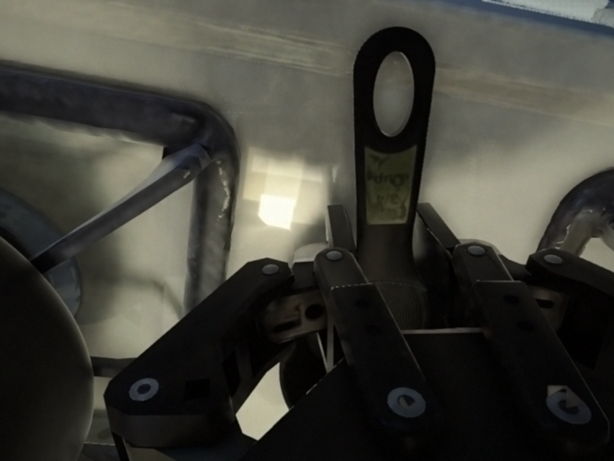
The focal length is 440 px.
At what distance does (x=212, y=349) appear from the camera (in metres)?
0.09

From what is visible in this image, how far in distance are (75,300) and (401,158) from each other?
19.8cm

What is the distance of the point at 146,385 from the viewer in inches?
3.21

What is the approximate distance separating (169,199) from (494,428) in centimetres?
17.6

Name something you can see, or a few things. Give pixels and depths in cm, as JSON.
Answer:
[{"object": "burner grate", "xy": [216, 165], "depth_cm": 17.2}]

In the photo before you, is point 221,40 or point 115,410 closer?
point 115,410

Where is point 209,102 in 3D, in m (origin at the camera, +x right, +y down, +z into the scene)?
(-0.038, -0.049, 0.169)

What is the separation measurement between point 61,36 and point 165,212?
8.8 centimetres

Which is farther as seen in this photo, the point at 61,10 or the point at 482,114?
the point at 482,114

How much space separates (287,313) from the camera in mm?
120

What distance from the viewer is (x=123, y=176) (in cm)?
21.2

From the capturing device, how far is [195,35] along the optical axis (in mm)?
156

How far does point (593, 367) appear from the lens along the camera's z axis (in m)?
0.12

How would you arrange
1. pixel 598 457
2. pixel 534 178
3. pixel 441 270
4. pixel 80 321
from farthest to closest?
pixel 80 321, pixel 534 178, pixel 441 270, pixel 598 457

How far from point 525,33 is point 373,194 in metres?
0.08

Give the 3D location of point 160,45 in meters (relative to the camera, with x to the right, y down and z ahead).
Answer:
(-0.054, -0.067, 0.159)

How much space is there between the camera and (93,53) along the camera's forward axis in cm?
15.9

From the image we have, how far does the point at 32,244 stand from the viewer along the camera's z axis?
0.22 meters
